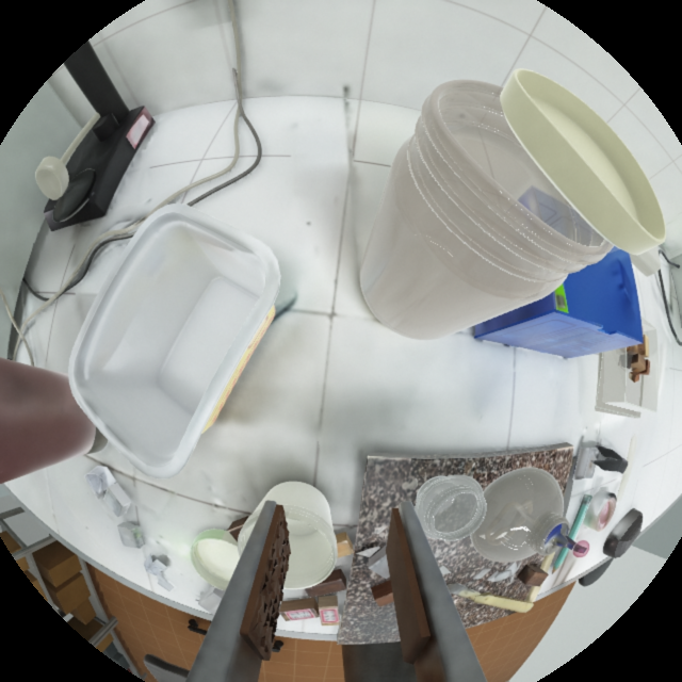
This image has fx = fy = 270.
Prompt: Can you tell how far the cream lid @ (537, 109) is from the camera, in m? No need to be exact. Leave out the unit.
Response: 0.04

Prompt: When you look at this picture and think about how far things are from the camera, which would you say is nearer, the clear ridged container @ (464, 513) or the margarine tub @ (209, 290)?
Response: clear ridged container

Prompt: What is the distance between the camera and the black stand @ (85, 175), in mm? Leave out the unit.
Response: 165

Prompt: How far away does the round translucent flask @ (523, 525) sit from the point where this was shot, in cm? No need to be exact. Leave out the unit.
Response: 12

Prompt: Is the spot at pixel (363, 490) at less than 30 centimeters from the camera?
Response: yes

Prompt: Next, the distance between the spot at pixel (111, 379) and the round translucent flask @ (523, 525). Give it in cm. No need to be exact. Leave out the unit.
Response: 28

